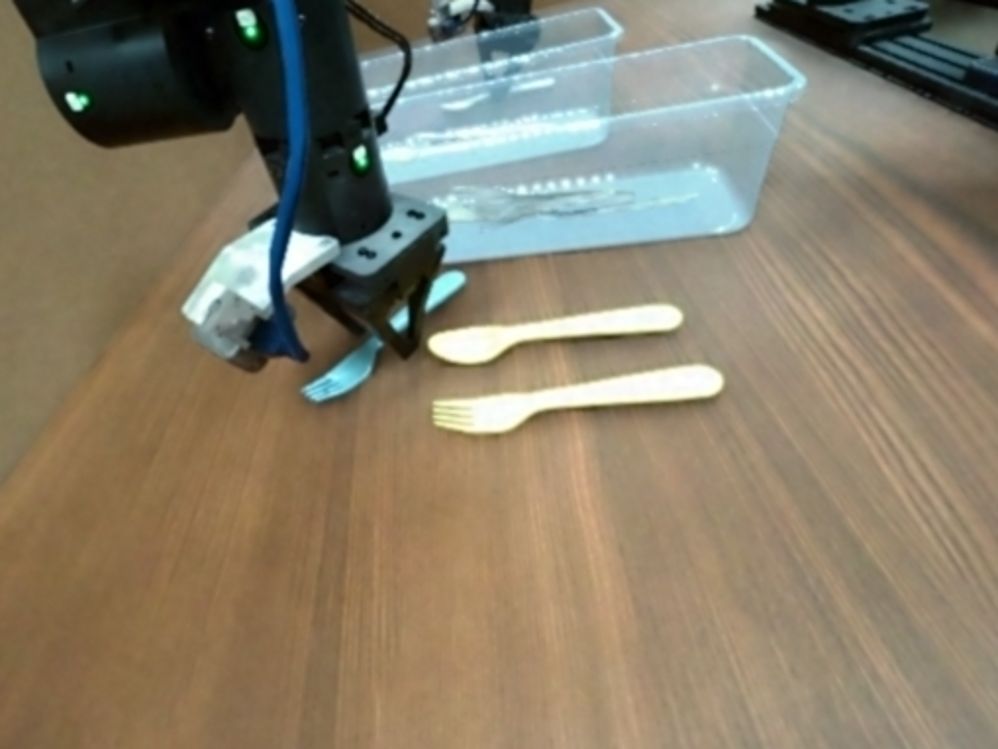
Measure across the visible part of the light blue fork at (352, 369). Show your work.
Actual size ≈ 5.4 cm
Edge pixels: (315, 398), (378, 350)
Apparent size = √((378 − 315)² + (398 − 350)²) = 79 px
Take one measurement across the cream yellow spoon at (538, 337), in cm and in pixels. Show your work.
Actual size ≈ 15.5 cm
Edge pixels: (431, 350), (680, 320)
Apparent size = √((680 − 431)² + (350 − 320)²) = 251 px
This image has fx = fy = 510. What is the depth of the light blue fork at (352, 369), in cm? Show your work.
Distance from the camera = focal length × actual size / apparent size = 510 × 5.4 / 79 = 34.9 cm
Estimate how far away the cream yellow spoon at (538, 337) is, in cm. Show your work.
Distance from the camera = focal length × actual size / apparent size = 510 × 15.5 / 251 = 31.5 cm
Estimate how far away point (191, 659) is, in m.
0.233
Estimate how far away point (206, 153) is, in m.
0.646
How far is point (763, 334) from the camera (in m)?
0.299
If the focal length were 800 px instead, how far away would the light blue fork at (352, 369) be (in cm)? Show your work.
Distance from the camera = focal length × actual size / apparent size = 800 × 5.4 / 79 = 54.7 cm
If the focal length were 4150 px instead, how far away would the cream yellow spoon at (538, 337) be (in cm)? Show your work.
Distance from the camera = focal length × actual size / apparent size = 4150 × 15.5 / 251 = 256.3 cm
